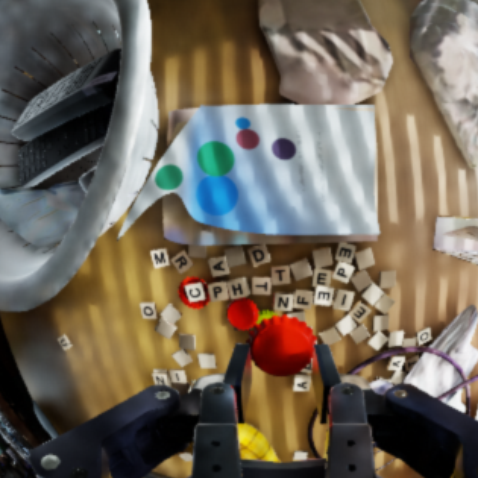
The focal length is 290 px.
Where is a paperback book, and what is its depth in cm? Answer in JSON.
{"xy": [239, 149], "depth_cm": 24.9}
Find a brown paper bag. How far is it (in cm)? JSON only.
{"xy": [351, 53], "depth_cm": 26.4}
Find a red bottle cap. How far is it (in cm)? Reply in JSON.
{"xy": [286, 346], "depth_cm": 12.2}
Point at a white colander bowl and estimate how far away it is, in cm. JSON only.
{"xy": [81, 0], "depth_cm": 14.8}
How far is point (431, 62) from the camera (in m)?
0.253
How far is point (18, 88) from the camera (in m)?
0.197
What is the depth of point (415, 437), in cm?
7.0
